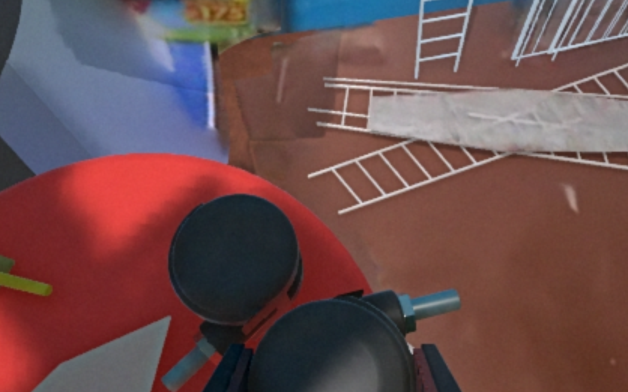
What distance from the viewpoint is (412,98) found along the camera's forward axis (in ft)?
2.532

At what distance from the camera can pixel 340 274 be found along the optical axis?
237 millimetres

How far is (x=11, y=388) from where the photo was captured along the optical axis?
0.742 ft

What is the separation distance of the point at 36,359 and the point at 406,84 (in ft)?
2.216

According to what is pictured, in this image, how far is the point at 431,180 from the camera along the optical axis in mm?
740

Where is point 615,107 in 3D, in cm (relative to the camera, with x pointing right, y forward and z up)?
(46.4, 74.9, 13.7)

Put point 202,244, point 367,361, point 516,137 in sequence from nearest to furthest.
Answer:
1. point 367,361
2. point 202,244
3. point 516,137

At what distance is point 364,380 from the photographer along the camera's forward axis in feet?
0.496

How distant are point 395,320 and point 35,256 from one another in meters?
0.179

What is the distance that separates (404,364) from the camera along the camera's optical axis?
15.6 cm

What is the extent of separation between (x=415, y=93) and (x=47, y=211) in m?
0.616

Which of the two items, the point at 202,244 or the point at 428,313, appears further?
the point at 202,244

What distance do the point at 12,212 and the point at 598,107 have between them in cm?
78.0

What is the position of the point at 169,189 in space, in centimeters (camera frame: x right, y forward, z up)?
(-7.3, 26.0, 0.3)

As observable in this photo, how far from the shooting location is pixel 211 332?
0.200m

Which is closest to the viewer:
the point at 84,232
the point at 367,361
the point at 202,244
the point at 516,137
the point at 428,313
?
the point at 367,361

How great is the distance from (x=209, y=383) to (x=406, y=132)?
2.111 feet

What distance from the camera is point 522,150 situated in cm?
72.6

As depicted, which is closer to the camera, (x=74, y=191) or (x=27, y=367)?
(x=27, y=367)

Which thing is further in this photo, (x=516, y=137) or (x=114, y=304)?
(x=516, y=137)

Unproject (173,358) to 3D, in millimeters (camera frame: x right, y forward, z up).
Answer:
(-61, 227, -70)

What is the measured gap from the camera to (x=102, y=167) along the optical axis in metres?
0.267

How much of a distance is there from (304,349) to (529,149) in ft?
2.182
